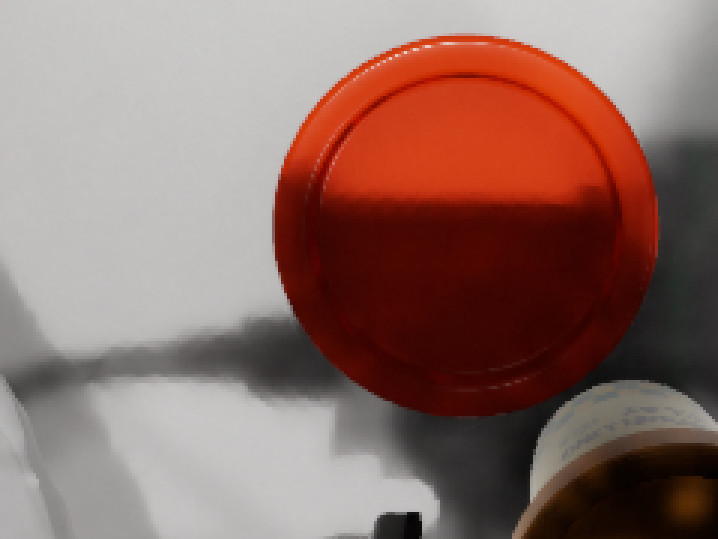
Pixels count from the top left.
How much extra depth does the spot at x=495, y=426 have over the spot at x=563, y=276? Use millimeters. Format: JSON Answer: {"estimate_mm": 59}
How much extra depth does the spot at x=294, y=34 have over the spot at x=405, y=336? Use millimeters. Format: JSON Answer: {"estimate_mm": 46}
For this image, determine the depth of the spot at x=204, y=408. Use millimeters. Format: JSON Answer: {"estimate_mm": 212}
